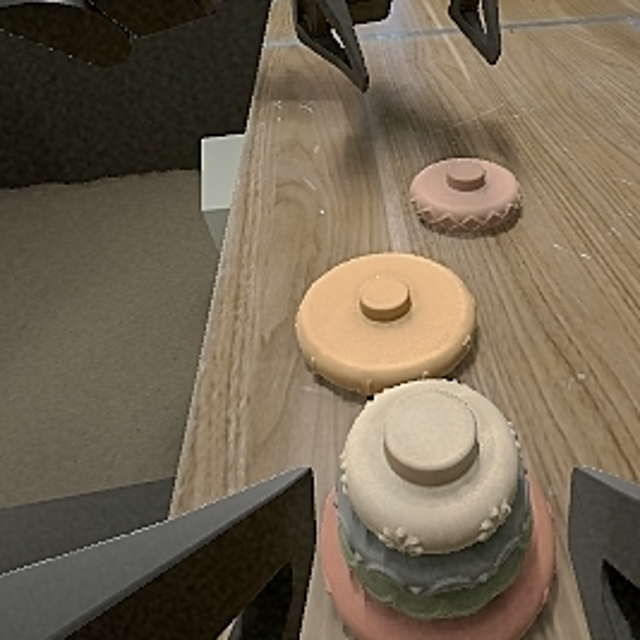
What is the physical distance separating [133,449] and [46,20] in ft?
3.365

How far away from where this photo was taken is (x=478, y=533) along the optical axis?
0.414 ft

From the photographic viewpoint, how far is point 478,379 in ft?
0.770

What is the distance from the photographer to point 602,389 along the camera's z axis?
0.710 feet

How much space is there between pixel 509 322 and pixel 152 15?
1.418 feet

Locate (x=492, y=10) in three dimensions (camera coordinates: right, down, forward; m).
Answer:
(0.117, -0.206, 0.311)

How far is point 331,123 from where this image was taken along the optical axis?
0.449 meters

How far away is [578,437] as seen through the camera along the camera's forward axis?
203mm

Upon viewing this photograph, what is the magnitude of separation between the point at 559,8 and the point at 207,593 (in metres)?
0.791

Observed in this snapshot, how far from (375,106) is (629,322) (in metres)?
0.320

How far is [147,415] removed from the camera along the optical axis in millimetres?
1383

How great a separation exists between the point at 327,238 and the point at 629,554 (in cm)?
29.3

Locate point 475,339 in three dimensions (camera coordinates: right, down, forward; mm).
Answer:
(84, 10, 252)

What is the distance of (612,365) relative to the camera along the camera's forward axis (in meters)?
0.224

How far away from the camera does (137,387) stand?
4.779 ft

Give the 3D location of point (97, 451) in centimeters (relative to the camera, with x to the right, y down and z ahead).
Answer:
(-49.4, 30.9, 133.7)

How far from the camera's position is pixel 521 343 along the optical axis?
0.244 metres
